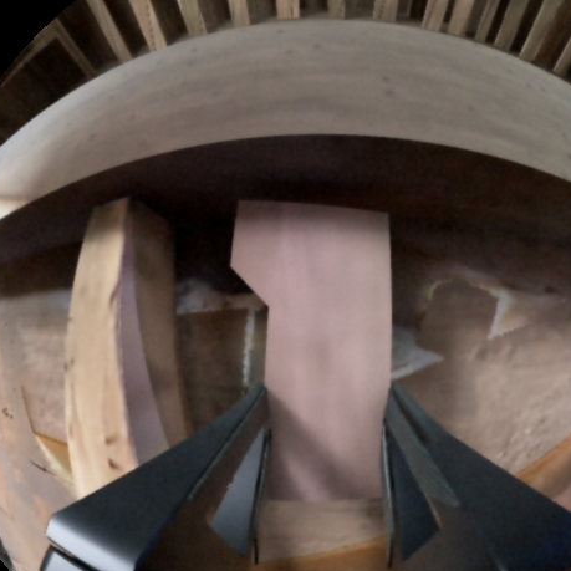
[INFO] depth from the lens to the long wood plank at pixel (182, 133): 95 mm
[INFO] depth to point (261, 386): 90 mm
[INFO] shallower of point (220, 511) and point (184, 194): point (220, 511)
